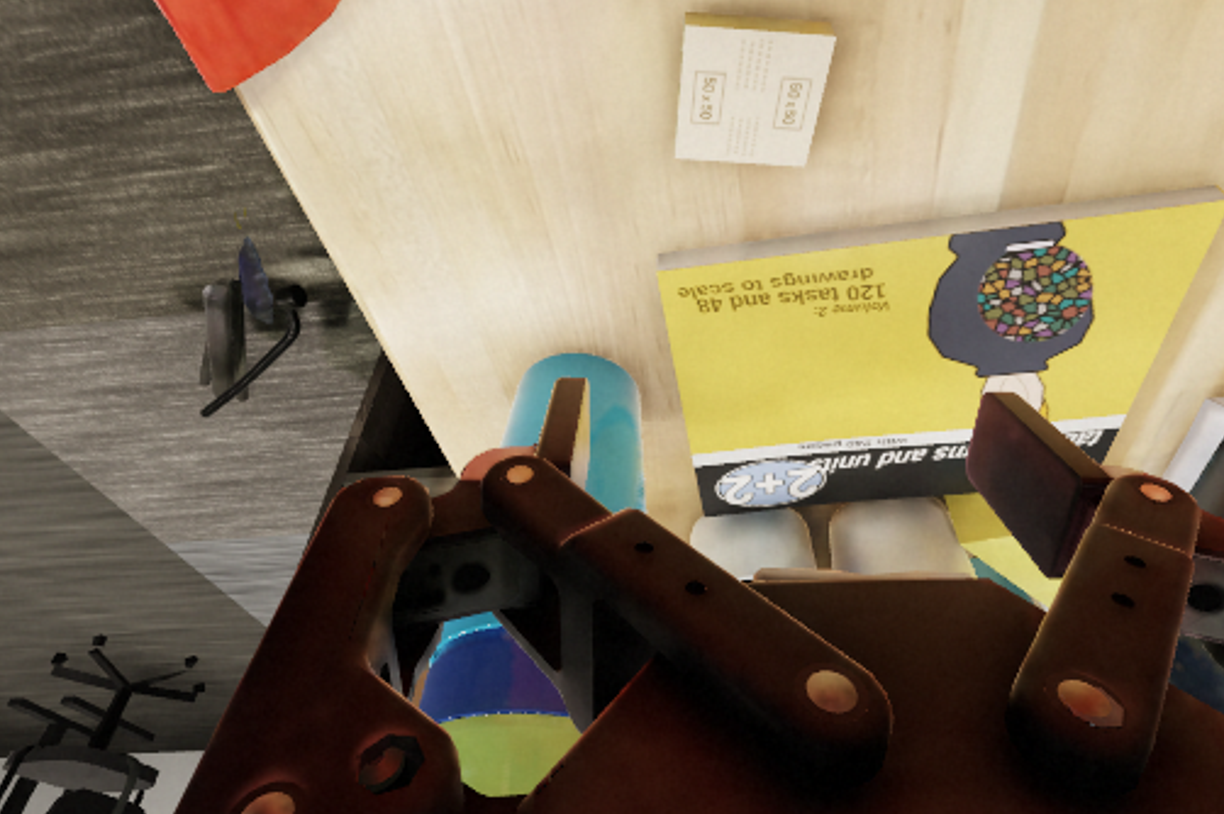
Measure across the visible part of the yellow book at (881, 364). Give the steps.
Actual size ~ 22.8 cm
Edge pixels: (678, 389), (1167, 330)
Size in the image = sqrt((1167 - 678)**2 + (389 - 330)**2) = 493 px
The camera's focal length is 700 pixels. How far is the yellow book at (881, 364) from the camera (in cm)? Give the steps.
Depth = focal length * actual size / size in the image = 700 * 22.8 / 493 = 32.4 cm
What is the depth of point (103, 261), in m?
1.59
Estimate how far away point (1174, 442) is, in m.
0.40
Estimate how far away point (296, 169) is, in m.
0.28
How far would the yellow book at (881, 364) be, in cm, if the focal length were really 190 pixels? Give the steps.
Depth = focal length * actual size / size in the image = 190 * 22.8 / 493 = 8.8 cm
